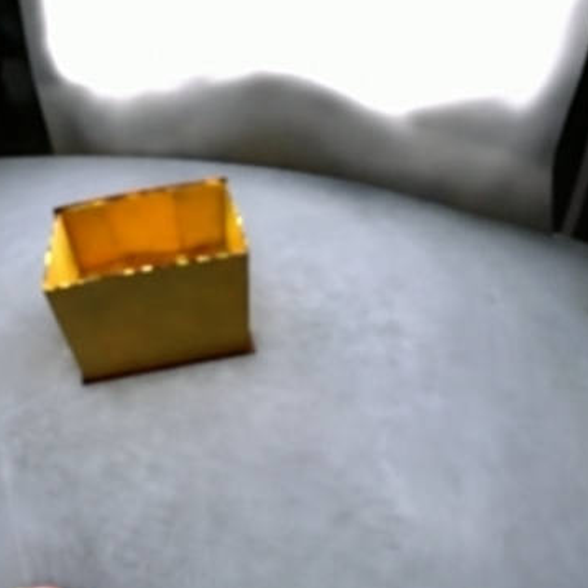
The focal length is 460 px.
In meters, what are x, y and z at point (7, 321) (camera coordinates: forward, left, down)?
(0.361, 0.261, 0.016)

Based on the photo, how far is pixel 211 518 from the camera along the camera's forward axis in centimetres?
25.2

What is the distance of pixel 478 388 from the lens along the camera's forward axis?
340 millimetres

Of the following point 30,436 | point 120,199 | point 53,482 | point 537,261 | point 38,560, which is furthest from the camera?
point 537,261

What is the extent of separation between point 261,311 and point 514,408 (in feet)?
0.734

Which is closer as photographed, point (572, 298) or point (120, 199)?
point (120, 199)

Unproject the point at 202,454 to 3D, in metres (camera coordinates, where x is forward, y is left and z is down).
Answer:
(0.284, 0.060, 0.105)

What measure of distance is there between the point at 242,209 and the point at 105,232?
183 mm

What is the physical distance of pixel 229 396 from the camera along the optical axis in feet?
1.048

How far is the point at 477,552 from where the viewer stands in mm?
244

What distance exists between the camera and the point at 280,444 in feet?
0.966

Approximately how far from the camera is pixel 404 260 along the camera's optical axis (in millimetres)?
449

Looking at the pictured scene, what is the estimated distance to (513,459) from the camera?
0.969ft

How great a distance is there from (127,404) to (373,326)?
0.682 feet

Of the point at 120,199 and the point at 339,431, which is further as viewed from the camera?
the point at 120,199

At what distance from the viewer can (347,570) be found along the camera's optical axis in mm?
234

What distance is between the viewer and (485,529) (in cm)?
25.5

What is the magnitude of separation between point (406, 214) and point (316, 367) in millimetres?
251

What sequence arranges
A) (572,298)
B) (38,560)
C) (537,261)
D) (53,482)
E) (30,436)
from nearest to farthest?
(38,560)
(53,482)
(30,436)
(572,298)
(537,261)

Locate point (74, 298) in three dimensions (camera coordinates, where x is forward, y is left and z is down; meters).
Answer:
(0.266, 0.137, -0.001)

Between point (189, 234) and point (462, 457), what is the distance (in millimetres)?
274

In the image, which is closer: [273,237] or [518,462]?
[518,462]

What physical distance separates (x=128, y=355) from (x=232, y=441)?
0.326 ft
